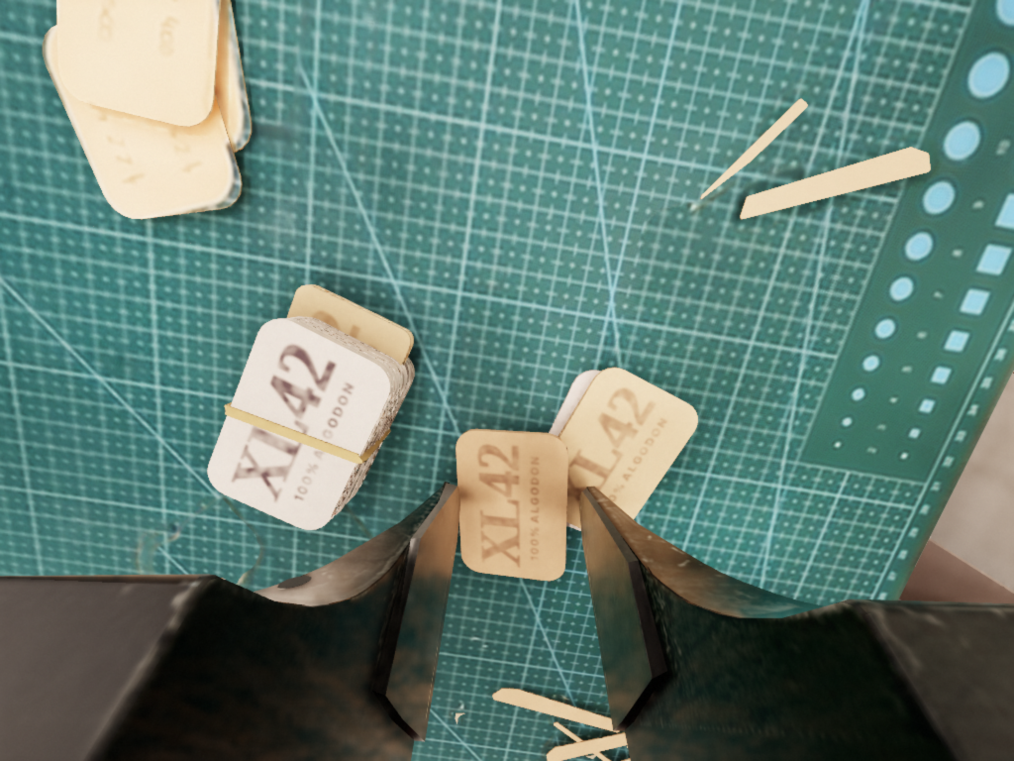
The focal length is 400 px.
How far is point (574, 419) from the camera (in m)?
0.14
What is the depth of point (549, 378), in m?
0.14
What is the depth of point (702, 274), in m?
0.13
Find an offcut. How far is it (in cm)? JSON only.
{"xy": [579, 748], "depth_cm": 18.0}
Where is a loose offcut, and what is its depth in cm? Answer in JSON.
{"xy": [806, 189], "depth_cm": 12.2}
